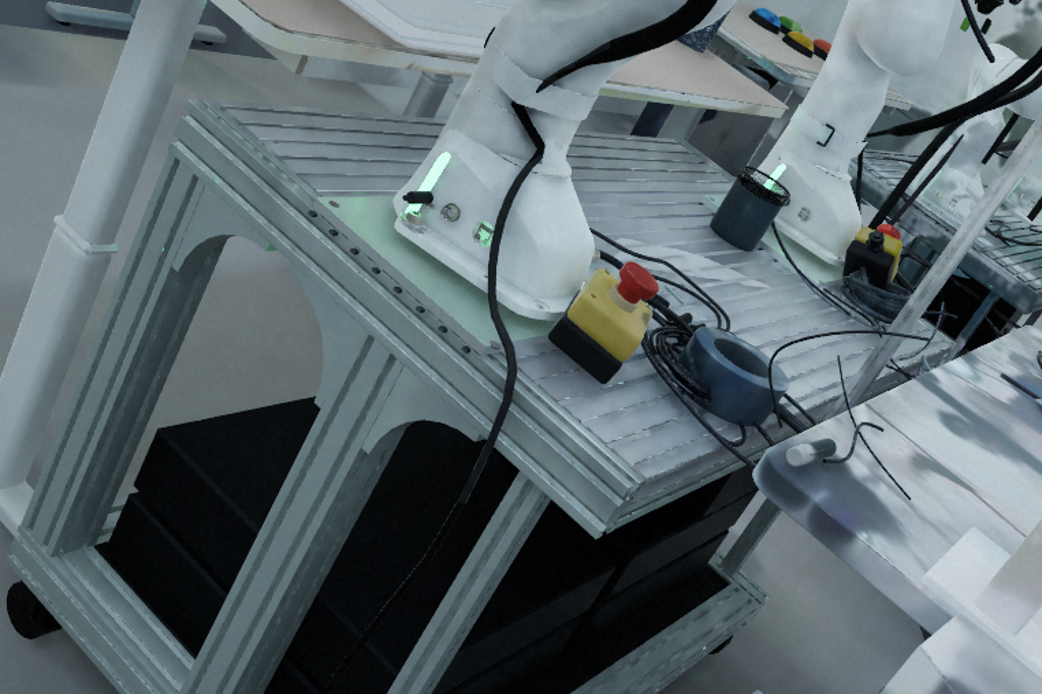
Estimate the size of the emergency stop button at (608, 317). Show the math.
True size ≈ 10.8 cm
Opposite edges: (573, 360), (647, 271)
Apparent size = √((647 − 573)² + (360 − 271)²) = 116 px
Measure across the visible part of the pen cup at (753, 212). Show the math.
True size ≈ 7.8 cm
Opposite edges: (726, 194), (771, 224)
Apparent size = √((771 − 726)² + (224 − 194)²) = 54 px
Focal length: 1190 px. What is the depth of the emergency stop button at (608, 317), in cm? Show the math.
Distance = focal length × true size / apparent size = 1190 × 10.8 / 116 = 110.8 cm
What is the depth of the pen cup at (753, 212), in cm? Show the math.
Distance = focal length × true size / apparent size = 1190 × 7.8 / 54 = 171.9 cm
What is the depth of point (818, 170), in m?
1.821
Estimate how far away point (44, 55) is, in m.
2.759
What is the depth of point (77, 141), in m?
2.510
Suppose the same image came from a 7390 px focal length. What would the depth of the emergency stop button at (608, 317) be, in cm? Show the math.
Distance = focal length × true size / apparent size = 7390 × 10.8 / 116 = 688.0 cm
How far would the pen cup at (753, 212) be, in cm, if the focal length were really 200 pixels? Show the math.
Distance = focal length × true size / apparent size = 200 × 7.8 / 54 = 28.9 cm
